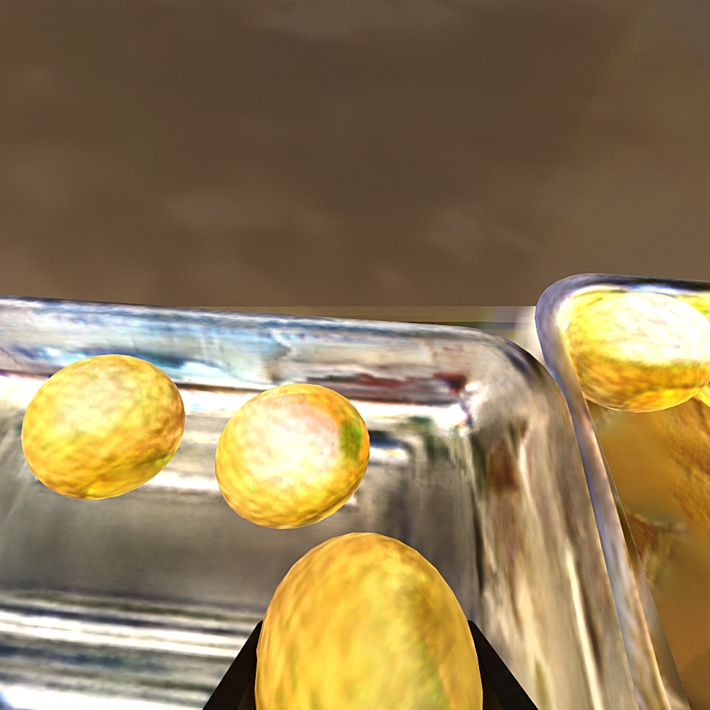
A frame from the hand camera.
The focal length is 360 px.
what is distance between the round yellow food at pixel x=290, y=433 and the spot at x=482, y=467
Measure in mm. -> 88
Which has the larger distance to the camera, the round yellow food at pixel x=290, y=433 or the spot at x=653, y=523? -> spot at x=653, y=523
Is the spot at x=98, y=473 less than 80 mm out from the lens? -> No
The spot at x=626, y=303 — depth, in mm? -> 147
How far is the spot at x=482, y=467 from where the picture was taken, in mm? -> 155
